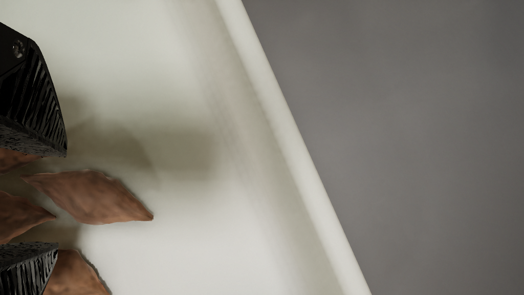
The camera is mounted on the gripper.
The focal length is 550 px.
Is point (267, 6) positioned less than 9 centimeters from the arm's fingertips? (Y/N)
N
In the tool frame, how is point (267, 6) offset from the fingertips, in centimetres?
right by 7.1 centimeters, up by 10.3 centimeters and forward by 8.7 centimeters
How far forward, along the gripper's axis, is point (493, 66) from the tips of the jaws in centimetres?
~10.8 centimeters
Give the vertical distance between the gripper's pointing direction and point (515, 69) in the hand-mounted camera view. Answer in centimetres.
up by 7.3 centimeters
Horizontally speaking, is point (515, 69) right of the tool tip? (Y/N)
Y
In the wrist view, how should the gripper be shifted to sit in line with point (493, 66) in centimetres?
right by 19.1 centimeters and up by 7.4 centimeters
